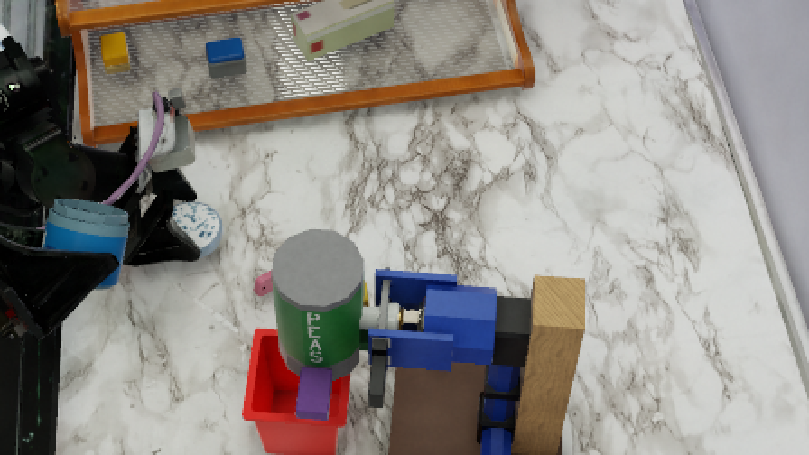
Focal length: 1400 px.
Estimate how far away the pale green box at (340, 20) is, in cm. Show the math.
Actual size: about 11.8 cm
Edges: (294, 39), (393, 0)
Size in the image = sqrt((393 - 294)^2 + (39 - 0)^2) = 106 px
Depth = focal length * actual size / size in the image = 1400 * 11.8 / 106 = 155.8 cm
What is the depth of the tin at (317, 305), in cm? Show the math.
Actual size: about 6.9 cm
Edges: (274, 305), (362, 305)
Size in the image = 362 - 274 = 88 px
Depth = focal length * actual size / size in the image = 1400 * 6.9 / 88 = 109.8 cm
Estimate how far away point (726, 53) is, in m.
1.522
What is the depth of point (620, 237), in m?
1.422
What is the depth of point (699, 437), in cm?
128.4
